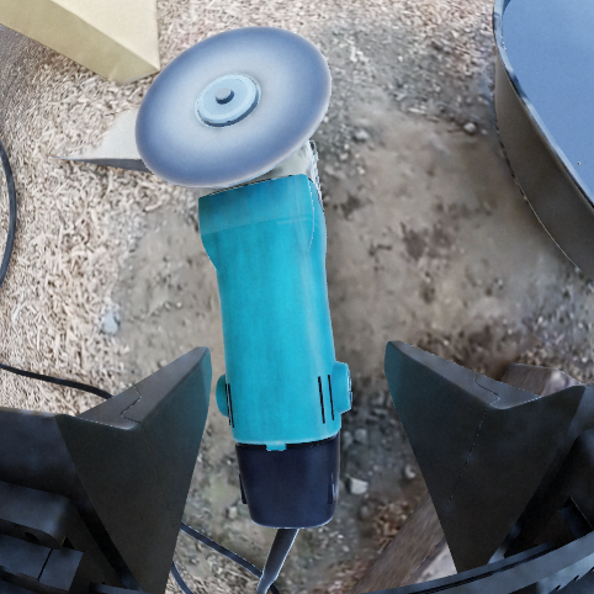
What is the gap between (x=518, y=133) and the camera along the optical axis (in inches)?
6.10

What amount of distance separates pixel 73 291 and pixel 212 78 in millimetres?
190

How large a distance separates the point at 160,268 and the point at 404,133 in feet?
0.647

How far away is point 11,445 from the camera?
3.5 centimetres

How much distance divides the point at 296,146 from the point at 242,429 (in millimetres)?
128

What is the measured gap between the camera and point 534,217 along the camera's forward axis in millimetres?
197

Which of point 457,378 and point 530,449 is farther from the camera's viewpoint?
point 457,378

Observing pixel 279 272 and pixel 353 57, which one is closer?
pixel 279 272

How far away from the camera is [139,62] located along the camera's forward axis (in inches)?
9.00

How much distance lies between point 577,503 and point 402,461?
0.182 metres

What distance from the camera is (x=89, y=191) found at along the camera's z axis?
244 mm

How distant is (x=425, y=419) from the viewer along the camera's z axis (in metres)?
0.085

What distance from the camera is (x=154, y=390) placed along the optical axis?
0.235 feet

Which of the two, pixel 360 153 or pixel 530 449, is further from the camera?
pixel 360 153

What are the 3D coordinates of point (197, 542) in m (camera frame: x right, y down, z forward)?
(-0.069, 0.179, 0.212)

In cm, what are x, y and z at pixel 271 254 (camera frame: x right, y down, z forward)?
(-1.1, -2.0, 16.4)

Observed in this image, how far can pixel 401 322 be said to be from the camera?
0.216m

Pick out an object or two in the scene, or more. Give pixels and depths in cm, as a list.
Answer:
- teal angle grinder (222, 120): 15.0 cm
- black extension cord (6, 263): 24.8 cm
